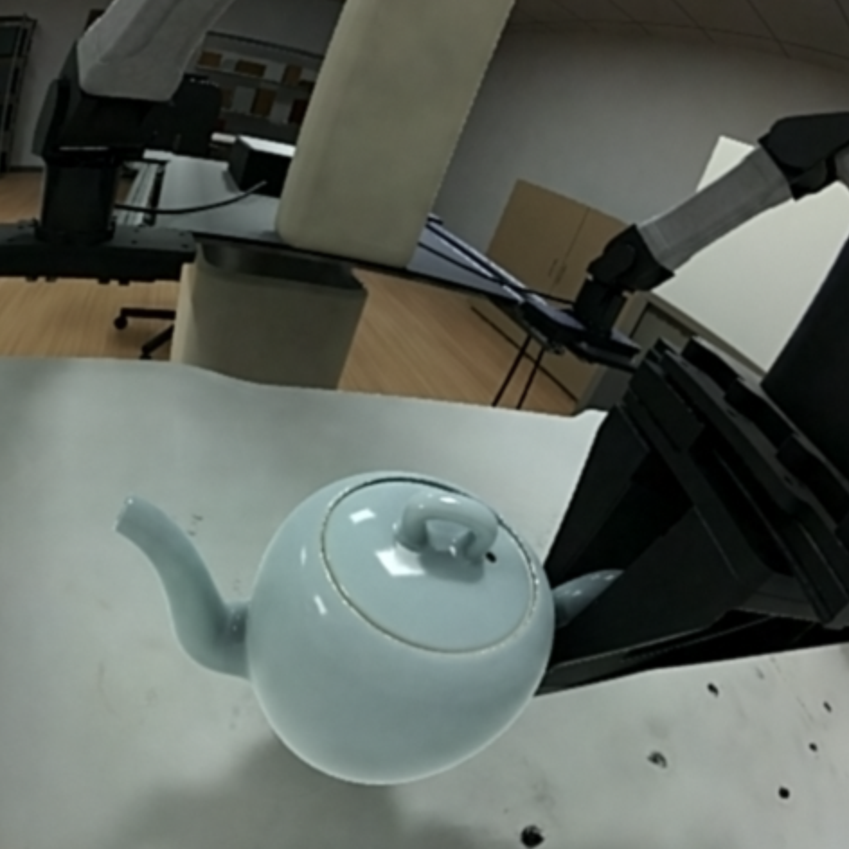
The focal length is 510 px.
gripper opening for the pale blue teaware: 3 cm.
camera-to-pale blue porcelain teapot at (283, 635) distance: 9 cm.
